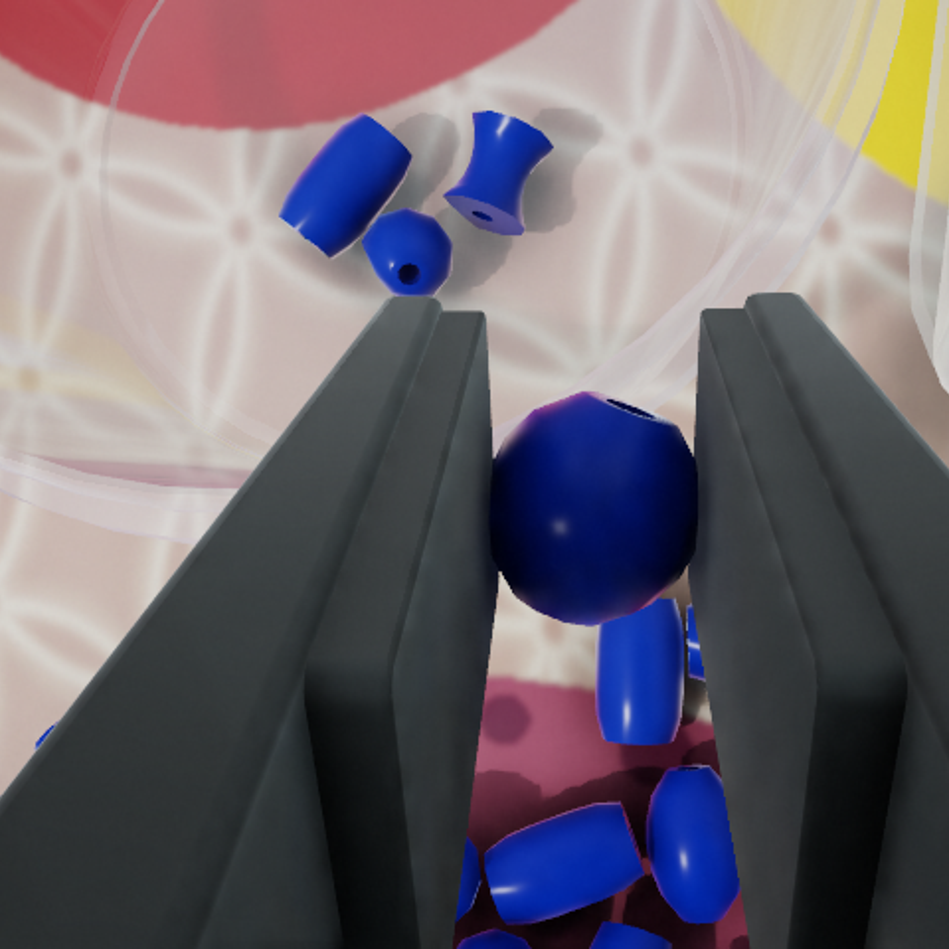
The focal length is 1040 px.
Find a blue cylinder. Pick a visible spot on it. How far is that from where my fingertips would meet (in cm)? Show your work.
Where the fingertips would meet: at (593, 451), depth ≈ 7.7 cm
Blue cylinder: at (643, 692), depth ≈ 16.7 cm
Forward = object depth - fingertip depth = 16.7 - 7.7 = 9.0 cm
Right of the fingertips ≈ 1.0 cm
Down from the fingertips ≈ 3.7 cm
Distance = √(forward² + right² + down²) = √(9.0² + 1.0² + 3.7²) = 9.8 cm
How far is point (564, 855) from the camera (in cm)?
16.3
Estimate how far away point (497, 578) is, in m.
0.079
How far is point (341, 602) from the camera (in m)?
0.039
